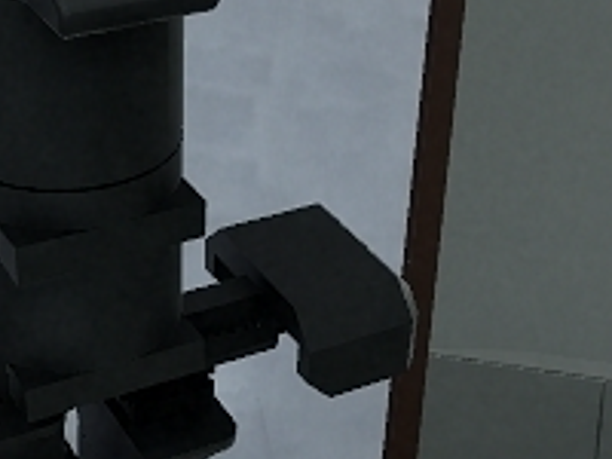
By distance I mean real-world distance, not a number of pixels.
distance between the point at (84, 325) and the point at (32, 114) = 2.3 inches
depth of the point at (56, 65) = 11.8 inches
distance from the point at (136, 157) to the point at (432, 166) = 39.6 inches
farther of the point at (32, 114) and the point at (546, 393) = the point at (546, 393)
range to the point at (78, 179) = 12.4 inches
